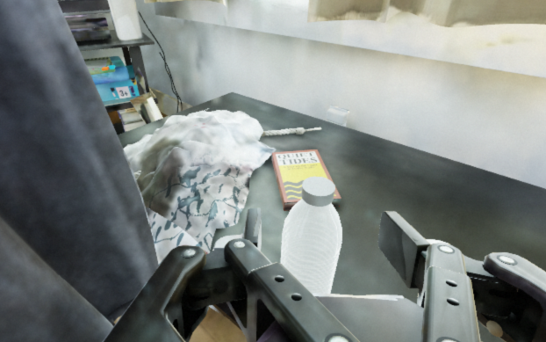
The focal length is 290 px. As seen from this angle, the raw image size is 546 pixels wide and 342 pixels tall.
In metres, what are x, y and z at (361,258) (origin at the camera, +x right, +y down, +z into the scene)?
(0.134, 0.133, 0.453)

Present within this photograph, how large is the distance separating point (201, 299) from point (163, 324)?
0.117 ft

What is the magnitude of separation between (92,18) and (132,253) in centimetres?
146.9

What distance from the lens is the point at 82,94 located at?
128mm

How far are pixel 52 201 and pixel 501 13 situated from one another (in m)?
0.722

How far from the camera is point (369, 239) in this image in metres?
0.485

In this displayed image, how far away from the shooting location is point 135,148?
2.187ft

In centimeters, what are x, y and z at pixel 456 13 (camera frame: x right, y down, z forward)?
(34.3, -29.5, 57.7)

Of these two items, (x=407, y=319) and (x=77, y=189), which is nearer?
(x=407, y=319)

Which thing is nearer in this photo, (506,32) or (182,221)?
(182,221)

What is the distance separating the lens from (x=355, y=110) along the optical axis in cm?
103.0

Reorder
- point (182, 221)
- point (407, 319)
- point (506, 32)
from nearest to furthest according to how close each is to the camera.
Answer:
point (407, 319) < point (182, 221) < point (506, 32)

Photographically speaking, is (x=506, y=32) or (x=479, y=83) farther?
(x=479, y=83)

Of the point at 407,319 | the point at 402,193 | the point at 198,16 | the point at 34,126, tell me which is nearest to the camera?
the point at 407,319

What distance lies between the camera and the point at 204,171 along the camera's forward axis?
553mm

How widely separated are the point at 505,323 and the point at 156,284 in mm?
126

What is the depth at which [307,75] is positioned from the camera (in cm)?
110.5

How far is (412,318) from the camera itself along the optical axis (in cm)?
8.6

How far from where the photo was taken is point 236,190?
0.550 metres

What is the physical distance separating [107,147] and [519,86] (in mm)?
895

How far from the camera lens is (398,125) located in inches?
37.43

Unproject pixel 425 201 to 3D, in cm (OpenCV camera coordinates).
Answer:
(28.6, 5.9, 56.9)

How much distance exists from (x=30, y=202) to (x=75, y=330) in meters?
0.061
